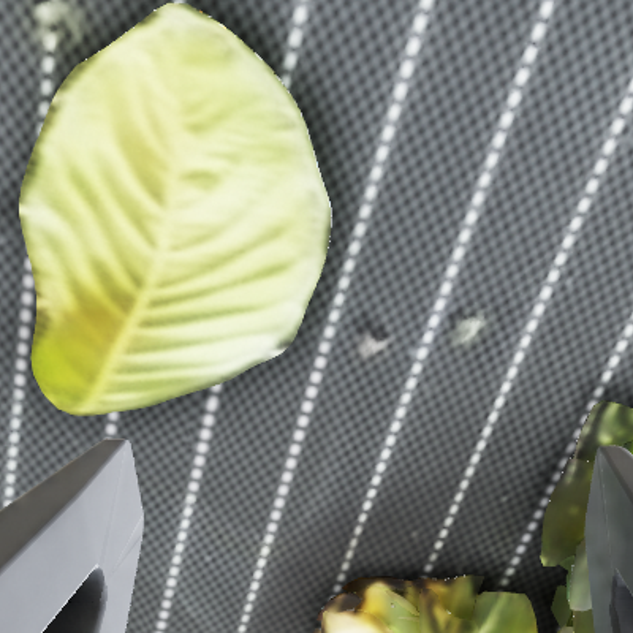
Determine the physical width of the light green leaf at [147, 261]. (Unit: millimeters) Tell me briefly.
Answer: Measured across, the light green leaf at [147, 261] comes to 58 millimeters.
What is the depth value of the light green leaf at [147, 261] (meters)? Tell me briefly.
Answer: Along the camera's viewing axis, the light green leaf at [147, 261] is 0.184 meters out.
